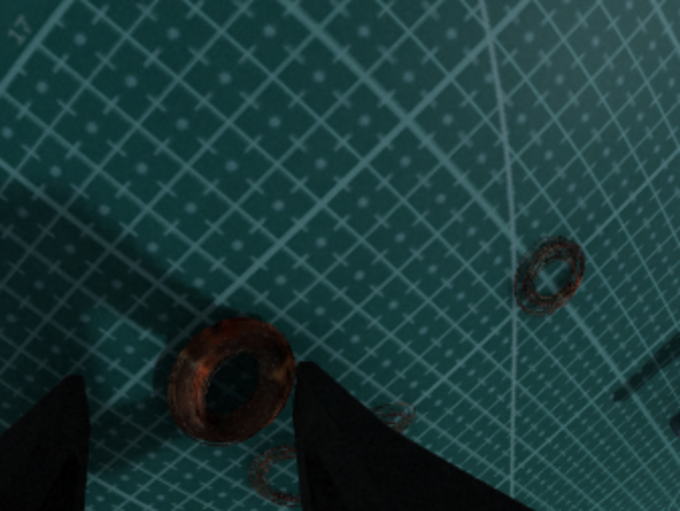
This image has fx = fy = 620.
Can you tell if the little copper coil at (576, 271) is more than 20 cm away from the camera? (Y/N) N.
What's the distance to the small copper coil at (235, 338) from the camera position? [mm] Roughly 110 mm.
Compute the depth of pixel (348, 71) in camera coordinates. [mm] Pixel (348, 71) sits about 96 mm away.
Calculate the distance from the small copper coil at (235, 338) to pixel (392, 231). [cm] About 3.4 cm apart.
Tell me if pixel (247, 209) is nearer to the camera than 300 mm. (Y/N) Y.
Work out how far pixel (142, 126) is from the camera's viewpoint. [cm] I'd estimate 9.4 cm.
